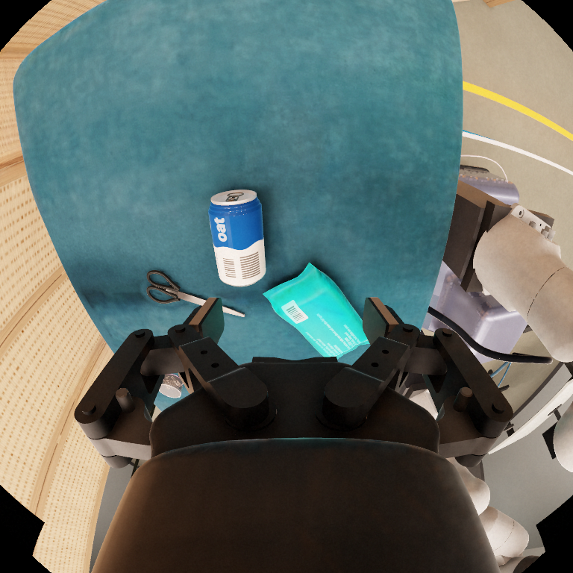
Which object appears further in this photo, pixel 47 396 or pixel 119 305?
pixel 47 396

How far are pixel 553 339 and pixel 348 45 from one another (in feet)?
1.446

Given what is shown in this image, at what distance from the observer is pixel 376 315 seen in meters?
0.126

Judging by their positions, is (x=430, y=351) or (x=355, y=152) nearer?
(x=430, y=351)

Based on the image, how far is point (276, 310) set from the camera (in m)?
0.390

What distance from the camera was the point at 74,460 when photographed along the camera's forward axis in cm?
70.6

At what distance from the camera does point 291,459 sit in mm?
25

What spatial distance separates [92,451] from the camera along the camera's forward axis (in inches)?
34.08

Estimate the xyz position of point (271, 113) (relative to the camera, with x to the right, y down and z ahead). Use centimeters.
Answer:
(-1.8, -20.6, 25.5)

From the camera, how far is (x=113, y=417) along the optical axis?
6.0cm

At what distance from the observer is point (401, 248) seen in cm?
36.3

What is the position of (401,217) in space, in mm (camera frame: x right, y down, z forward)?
(165, -99, 334)

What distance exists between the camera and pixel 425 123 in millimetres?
252

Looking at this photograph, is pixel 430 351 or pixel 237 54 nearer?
pixel 430 351

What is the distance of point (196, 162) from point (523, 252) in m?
0.476

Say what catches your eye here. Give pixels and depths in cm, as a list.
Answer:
- teal wet wipes pack (312,315): 38.5 cm
- blue white drink can (244,265): 30.6 cm
- scissors (183,295): 40.4 cm

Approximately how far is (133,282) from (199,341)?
0.389 meters

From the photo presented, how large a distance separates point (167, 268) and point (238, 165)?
0.658 feet
